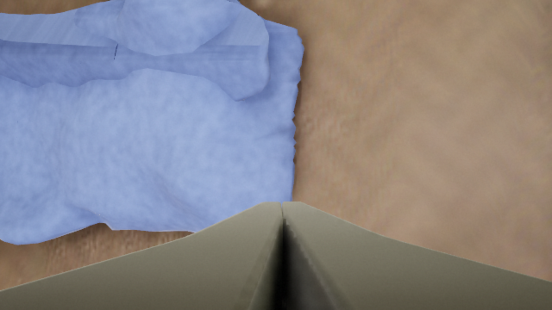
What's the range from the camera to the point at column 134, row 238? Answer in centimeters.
20.5cm
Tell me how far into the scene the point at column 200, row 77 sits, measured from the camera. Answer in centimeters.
16.5cm
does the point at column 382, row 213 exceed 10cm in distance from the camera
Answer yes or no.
Yes
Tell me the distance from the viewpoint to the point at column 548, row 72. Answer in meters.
0.150m
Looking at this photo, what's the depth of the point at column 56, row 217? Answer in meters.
0.195m
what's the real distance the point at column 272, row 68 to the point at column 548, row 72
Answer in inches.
3.0in
